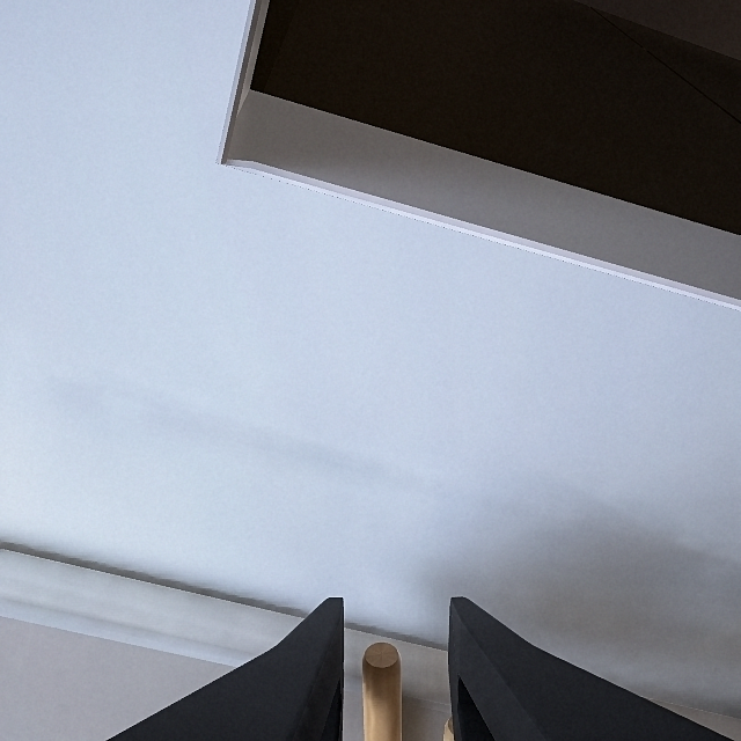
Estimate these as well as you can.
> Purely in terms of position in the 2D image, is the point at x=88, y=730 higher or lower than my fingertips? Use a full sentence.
The point at x=88, y=730 is lower in the 2D image.
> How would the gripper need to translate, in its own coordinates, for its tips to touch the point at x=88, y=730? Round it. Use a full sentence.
Seen from the gripper's frame, the fingertips reach the point at x=88, y=730 by moving 6 centimetres to the left, 3 centimetres down and 1 centimetre forward.
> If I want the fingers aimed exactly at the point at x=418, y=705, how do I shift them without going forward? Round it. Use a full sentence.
Depth aside, aligning with the point at x=418, y=705 needs a move of 0 centimetres to the right and 2 centimetres down.
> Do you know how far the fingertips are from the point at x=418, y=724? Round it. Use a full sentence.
From the end effector fingertips to the point at x=418, y=724 it is 3 centimetres.
